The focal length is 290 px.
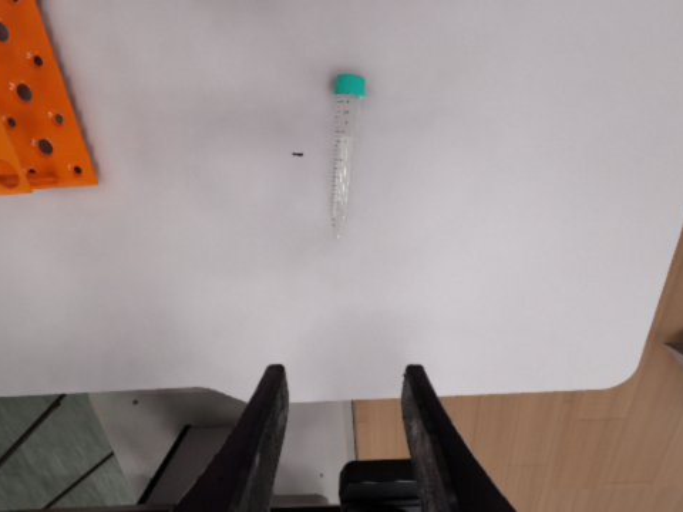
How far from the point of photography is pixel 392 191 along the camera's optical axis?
231mm

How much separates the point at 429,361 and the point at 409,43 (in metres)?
0.271

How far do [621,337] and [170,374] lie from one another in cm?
44.8

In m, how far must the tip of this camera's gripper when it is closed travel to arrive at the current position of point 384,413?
1.366

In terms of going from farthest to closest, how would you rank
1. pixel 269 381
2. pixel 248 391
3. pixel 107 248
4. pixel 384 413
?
pixel 384 413 > pixel 248 391 > pixel 107 248 > pixel 269 381

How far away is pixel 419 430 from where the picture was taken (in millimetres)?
91

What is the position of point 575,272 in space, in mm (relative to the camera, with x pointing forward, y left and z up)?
(248, -207, -15)

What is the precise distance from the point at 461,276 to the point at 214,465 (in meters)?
0.229

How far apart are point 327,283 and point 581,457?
1.843m

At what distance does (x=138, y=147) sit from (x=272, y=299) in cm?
16.1

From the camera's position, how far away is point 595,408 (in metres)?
1.241

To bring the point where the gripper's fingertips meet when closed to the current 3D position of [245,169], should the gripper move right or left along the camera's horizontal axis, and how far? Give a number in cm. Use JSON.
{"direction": "left", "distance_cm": 7.7}

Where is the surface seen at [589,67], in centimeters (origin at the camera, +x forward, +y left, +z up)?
(19.7, -17.5, 13.2)

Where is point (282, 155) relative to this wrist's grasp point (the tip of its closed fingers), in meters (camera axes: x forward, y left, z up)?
(0.110, 0.047, 0.127)

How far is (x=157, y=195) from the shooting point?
24.0cm

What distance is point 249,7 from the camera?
194mm

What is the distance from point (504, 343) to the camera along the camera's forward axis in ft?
0.901

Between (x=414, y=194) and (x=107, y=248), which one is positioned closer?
(x=414, y=194)

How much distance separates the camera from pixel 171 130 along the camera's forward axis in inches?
8.75

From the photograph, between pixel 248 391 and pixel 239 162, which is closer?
pixel 239 162

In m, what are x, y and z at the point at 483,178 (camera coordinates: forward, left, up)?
(0.225, -0.113, 0.061)

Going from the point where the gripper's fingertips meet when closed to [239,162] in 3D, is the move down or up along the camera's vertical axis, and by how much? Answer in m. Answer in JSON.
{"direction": "up", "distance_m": 0.122}

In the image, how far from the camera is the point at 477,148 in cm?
21.7

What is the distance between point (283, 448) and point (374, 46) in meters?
0.699

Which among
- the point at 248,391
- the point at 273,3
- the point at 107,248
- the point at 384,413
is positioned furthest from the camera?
the point at 384,413

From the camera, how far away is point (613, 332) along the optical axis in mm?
266

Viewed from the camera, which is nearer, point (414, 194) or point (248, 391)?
point (414, 194)
